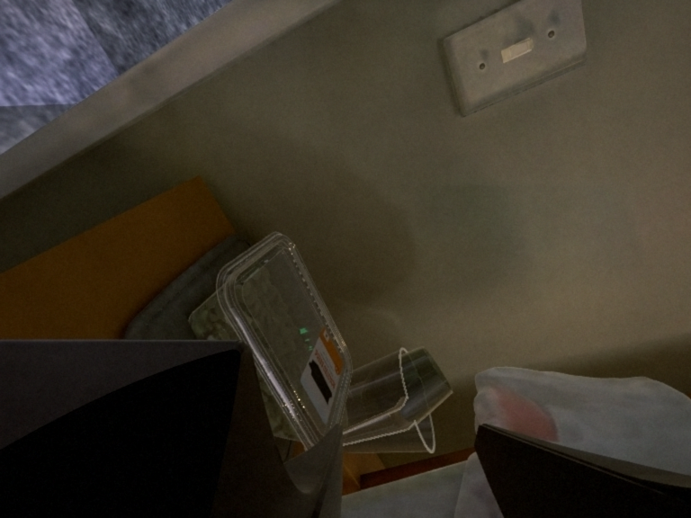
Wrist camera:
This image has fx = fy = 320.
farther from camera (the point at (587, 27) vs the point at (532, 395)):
The point at (587, 27)
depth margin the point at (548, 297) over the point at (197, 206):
0.08 metres
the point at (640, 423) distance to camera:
0.15 metres
